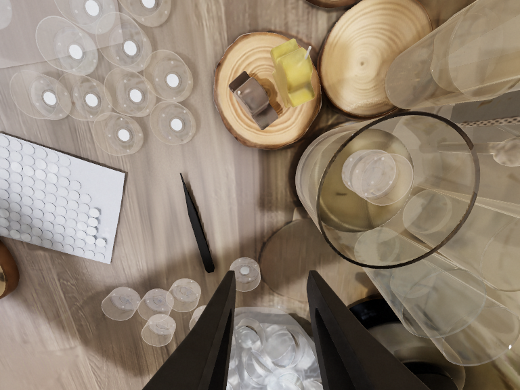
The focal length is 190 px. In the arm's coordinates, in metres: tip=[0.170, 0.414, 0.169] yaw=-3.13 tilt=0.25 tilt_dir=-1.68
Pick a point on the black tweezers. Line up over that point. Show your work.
Black tweezers: pixel (207, 256)
Where the gripper would land: (261, 202)
Error right in the image ~ -0.063 m
Error up in the image ~ -0.064 m
Image right, in the arm's axes = (cos(yaw), sin(yaw)) = (cos(-3.13), sin(-3.13)) = (-1.000, -0.012)
Image up, in the arm's axes = (-sin(yaw), cos(yaw)) = (0.012, -1.000)
Move = error right * image right + error up * image up = -0.063 * (-1.000, -0.012) + (-0.064) * (0.012, -1.000) = (0.062, 0.065) m
Target = tip + move = (0.170, 0.414) + (0.062, 0.065) = (0.232, 0.479) m
Length of the move = sqrt(0.062**2 + 0.065**2) = 0.090 m
Already lined up (within 0.02 m)? 0.090 >= 0.02, so no
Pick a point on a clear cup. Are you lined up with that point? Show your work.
Clear cup: pixel (162, 118)
Where the gripper would land: (261, 202)
Error right in the image ~ -0.094 m
Error up in the image ~ 0.086 m
Image right, in the arm's axes = (cos(yaw), sin(yaw)) = (cos(-3.13), sin(-3.13)) = (-1.000, -0.012)
Image up, in the arm's axes = (-sin(yaw), cos(yaw)) = (0.012, -1.000)
Move = error right * image right + error up * image up = -0.094 * (-1.000, -0.012) + 0.086 * (0.012, -1.000) = (0.095, -0.085) m
Target = tip + move = (0.170, 0.414) + (0.095, -0.085) = (0.265, 0.329) m
Length of the move = sqrt(0.095**2 + (-0.085)**2) = 0.127 m
Lined up (within 0.02 m)? 0.127 >= 0.02, so no
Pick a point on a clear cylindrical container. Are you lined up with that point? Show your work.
Clear cylindrical container: pixel (455, 291)
Where the gripper would land: (261, 202)
Error right in the image ~ 0.167 m
Error up in the image ~ -0.062 m
Image right, in the arm's axes = (cos(yaw), sin(yaw)) = (cos(-3.13), sin(-3.13)) = (-1.000, -0.012)
Image up, in the arm's axes = (-sin(yaw), cos(yaw)) = (0.012, -1.000)
Move = error right * image right + error up * image up = 0.167 * (-1.000, -0.012) + (-0.062) * (0.012, -1.000) = (-0.168, 0.060) m
Target = tip + move = (0.170, 0.414) + (-0.168, 0.060) = (0.002, 0.474) m
Length of the move = sqrt((-0.168)**2 + 0.060**2) = 0.178 m
Lined up (within 0.02 m)? 0.178 >= 0.02, so no
